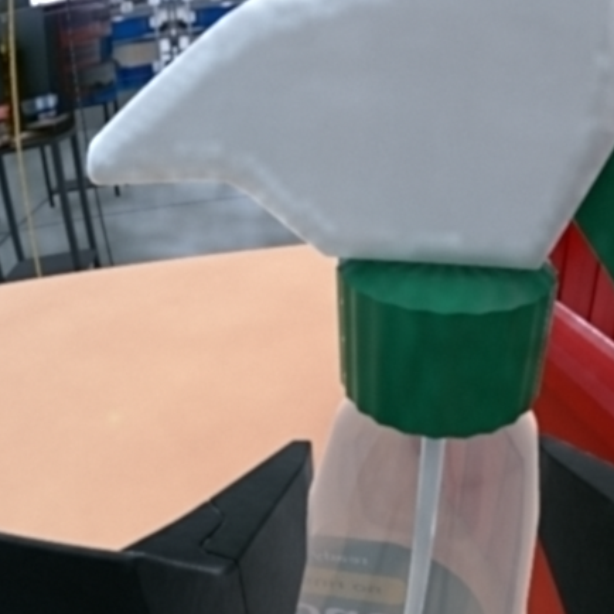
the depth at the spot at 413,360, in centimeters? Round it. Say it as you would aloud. six centimetres
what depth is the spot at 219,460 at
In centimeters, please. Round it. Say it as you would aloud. forty-two centimetres
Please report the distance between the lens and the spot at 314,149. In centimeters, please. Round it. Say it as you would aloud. six centimetres
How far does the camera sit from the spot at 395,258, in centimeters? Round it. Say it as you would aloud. seven centimetres
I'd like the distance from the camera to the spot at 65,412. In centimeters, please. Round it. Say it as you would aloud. forty-nine centimetres
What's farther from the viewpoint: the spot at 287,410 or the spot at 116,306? the spot at 116,306
